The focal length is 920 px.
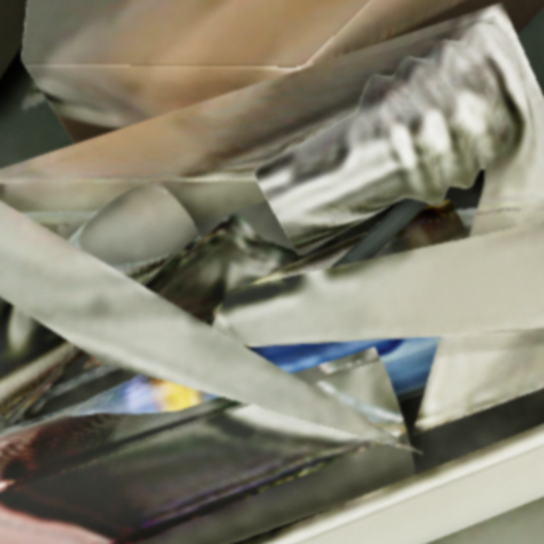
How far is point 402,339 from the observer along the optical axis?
0.502 ft

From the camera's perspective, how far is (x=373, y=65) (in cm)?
16.5

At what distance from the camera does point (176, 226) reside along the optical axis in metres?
0.18

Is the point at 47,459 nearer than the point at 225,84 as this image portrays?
Yes

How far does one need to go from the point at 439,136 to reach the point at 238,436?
0.06 meters

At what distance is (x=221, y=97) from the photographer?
163 millimetres

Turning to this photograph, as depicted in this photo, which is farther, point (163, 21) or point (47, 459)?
point (163, 21)

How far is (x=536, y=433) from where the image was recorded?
13.0cm

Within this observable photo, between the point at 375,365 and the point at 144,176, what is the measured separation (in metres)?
0.06

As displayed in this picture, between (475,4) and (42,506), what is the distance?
0.442 feet

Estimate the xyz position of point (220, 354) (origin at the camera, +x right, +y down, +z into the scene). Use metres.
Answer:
(-0.008, 0.014, 0.150)

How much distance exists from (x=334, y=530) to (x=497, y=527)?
2.35 inches

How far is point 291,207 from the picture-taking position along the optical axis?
6.40 inches

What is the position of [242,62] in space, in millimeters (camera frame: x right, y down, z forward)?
(-5, -36, 165)

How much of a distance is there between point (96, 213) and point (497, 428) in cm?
8.5

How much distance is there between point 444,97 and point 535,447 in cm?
6.1

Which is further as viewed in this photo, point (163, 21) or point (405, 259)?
point (163, 21)

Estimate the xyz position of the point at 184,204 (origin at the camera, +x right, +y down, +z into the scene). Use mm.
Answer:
(-17, -13, 186)

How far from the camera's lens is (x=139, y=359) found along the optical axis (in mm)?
152

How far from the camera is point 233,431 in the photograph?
147mm

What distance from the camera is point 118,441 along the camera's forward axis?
0.15 meters
